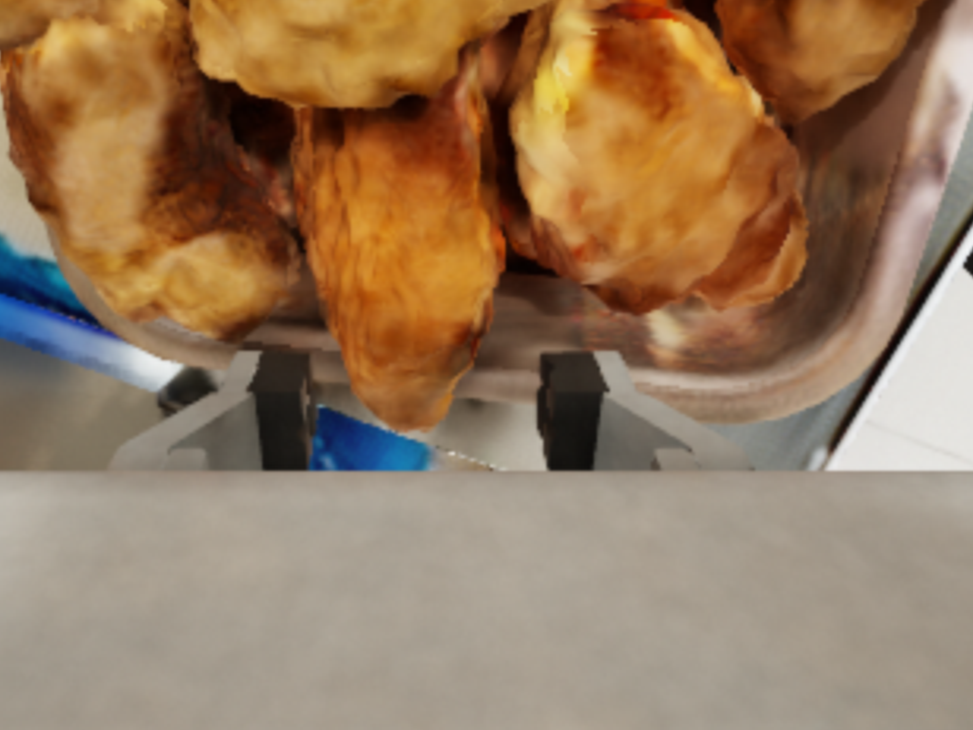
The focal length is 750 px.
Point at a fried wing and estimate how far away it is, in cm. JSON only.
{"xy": [102, 156], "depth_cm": 14.9}
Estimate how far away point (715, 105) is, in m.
0.129
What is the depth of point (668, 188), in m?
0.130
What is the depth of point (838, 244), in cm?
16.4
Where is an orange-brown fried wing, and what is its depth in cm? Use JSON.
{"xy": [412, 289], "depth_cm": 15.7}
